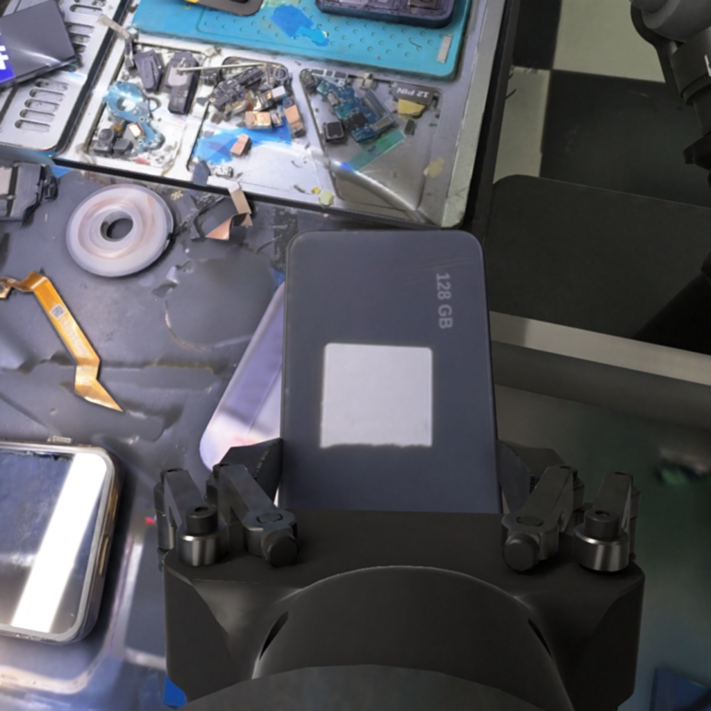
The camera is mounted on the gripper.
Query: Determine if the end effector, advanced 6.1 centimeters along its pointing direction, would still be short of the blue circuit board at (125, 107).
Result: yes
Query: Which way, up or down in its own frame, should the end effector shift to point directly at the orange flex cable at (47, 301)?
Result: up
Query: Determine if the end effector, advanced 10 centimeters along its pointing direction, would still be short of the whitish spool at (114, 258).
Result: no
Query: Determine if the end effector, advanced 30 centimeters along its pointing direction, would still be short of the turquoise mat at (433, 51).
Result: no
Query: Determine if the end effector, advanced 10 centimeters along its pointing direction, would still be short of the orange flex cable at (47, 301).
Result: no
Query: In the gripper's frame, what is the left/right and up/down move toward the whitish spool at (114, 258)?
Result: left 13.4 centimeters, up 6.7 centimeters
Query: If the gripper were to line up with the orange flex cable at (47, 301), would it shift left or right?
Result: left
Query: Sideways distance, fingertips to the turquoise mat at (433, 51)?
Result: right 2.6 centimeters
